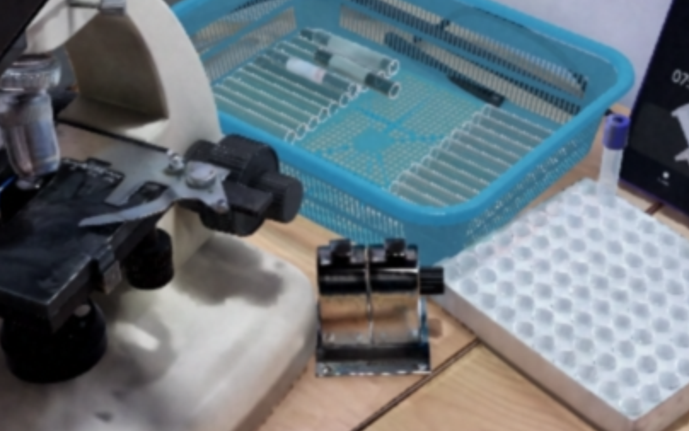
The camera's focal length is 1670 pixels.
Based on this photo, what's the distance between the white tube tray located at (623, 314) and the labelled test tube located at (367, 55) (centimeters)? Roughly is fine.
about 32 cm
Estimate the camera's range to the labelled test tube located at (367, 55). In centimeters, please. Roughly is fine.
about 120 cm
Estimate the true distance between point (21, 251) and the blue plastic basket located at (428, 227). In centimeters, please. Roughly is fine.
about 29 cm
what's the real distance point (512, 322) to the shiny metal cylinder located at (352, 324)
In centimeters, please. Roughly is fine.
about 9 cm
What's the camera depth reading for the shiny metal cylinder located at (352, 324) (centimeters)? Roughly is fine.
about 98 cm
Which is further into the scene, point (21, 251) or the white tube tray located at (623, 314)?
the white tube tray located at (623, 314)
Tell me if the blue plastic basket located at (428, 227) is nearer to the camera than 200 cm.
yes
